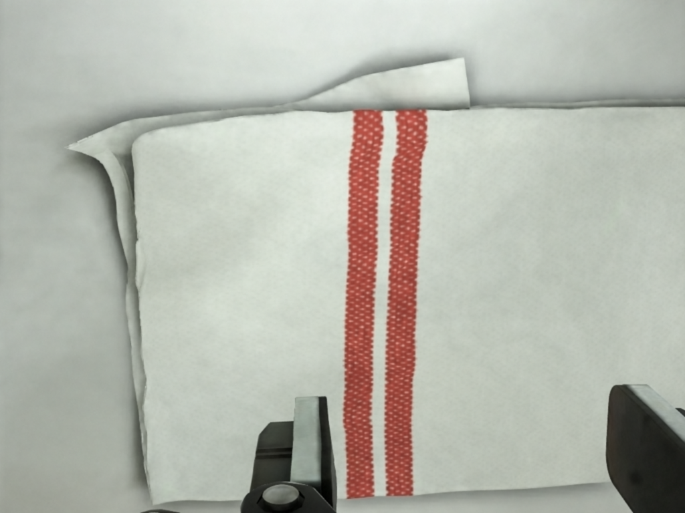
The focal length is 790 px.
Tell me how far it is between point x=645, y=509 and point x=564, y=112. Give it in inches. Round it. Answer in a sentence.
Point x=645, y=509 and point x=564, y=112 sit about 6 in from each other.
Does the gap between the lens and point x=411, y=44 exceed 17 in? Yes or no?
No.
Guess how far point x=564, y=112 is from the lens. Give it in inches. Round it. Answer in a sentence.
The depth at point x=564, y=112 is 10 in.
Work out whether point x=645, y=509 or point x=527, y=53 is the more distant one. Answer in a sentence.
Of point x=645, y=509 and point x=527, y=53, the one with the larger depth is point x=527, y=53.
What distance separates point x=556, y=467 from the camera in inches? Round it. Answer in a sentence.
From the lens, point x=556, y=467 is about 11 in away.
